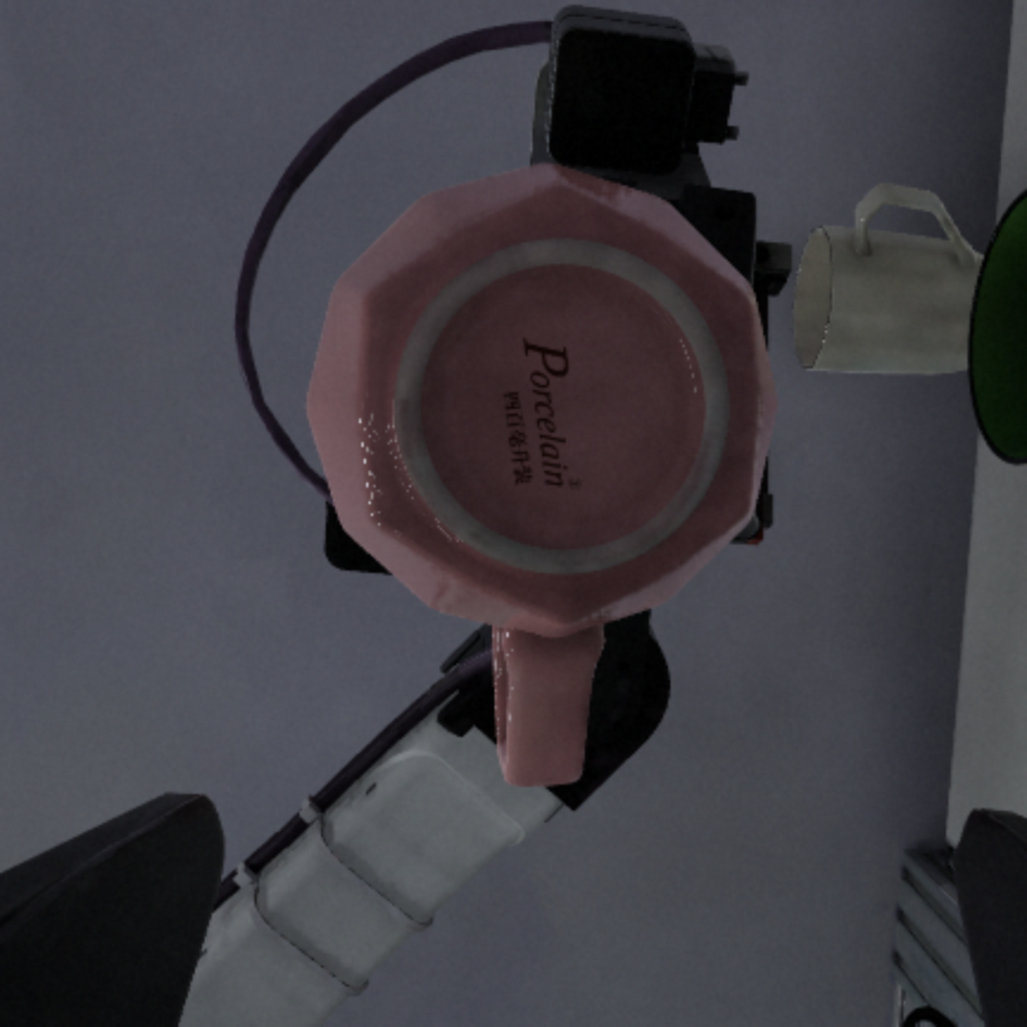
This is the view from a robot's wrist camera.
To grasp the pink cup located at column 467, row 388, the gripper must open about sixty-eight millimetres.
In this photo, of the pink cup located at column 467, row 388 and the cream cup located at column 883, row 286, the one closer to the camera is the pink cup.
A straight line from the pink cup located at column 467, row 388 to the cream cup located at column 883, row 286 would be five hundred fifty-one millimetres long.
